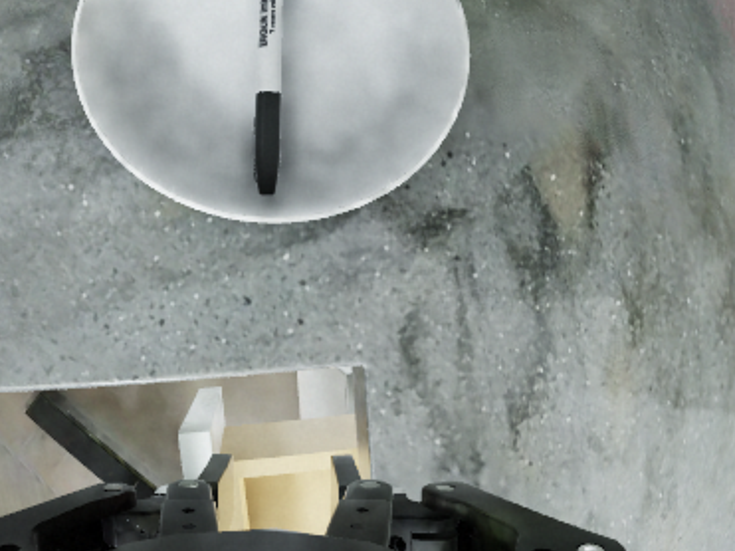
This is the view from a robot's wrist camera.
Distance of the spot at pixel 625,54 from the lens? (in cm) Answer in JSON. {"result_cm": 32.9}
Please tell me whether the spot at pixel 201,385 or the spot at pixel 524,387 is farther from the camera. Answer in JSON. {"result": "spot at pixel 201,385"}
Need to know the nearer one: the spot at pixel 442,155 or the spot at pixel 115,542. Answer in JSON. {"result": "spot at pixel 115,542"}
If I'm looking through this camera, how far away is the spot at pixel 537,201? (in cm) Answer in JSON. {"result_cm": 30.7}
How far does the spot at pixel 706,58 lie from the point of view of this shot? (in cm) Answer in JSON. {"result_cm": 34.9}
